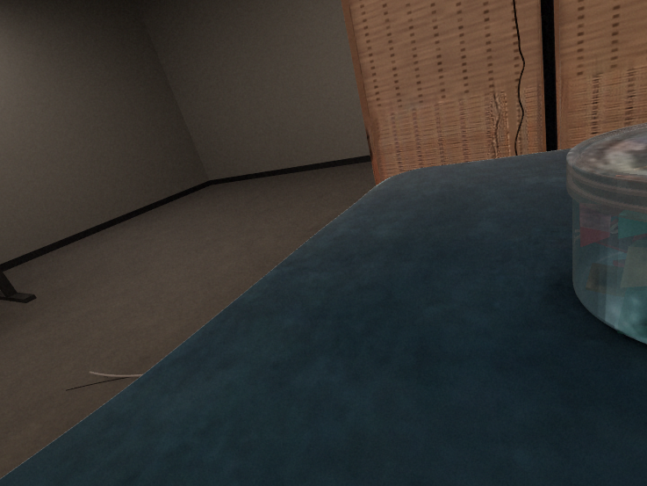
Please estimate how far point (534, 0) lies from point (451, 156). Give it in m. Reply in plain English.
Looks like 0.349 m.
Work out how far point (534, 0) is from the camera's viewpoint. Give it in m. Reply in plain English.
Depth: 0.667 m.
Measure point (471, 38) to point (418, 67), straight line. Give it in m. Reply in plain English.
Close to 0.129 m.
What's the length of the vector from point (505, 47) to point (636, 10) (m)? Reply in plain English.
About 0.228 m.
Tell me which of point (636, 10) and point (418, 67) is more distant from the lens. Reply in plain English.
My answer is point (418, 67).
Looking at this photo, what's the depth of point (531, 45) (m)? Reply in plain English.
0.701 m, roughly.
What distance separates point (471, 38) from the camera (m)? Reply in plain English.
I'd estimate 0.747 m.
